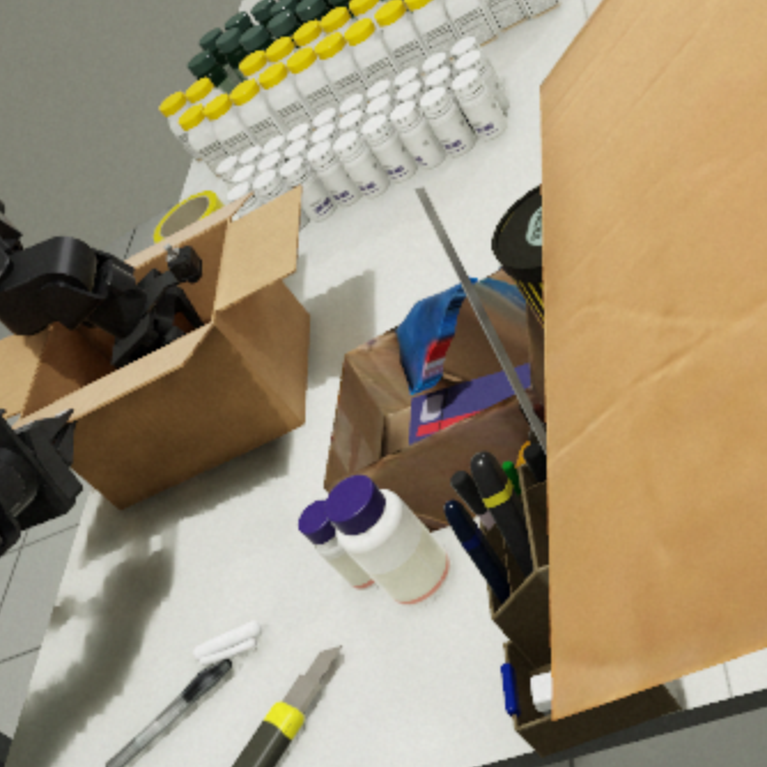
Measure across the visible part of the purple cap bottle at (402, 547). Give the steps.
Real size: about 5.6 cm
Opposite edges: (372, 577), (424, 527)
Size in pixels = sqrt((424 - 372)^2 + (577 - 527)^2) = 72 px
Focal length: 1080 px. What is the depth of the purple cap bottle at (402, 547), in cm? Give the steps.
Depth = focal length * real size / size in pixels = 1080 * 5.6 / 72 = 84.0 cm
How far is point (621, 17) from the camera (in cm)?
61.7
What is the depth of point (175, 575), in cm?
104.5
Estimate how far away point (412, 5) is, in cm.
144.4
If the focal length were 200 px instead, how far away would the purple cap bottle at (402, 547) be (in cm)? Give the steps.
Depth = focal length * real size / size in pixels = 200 * 5.6 / 72 = 15.6 cm
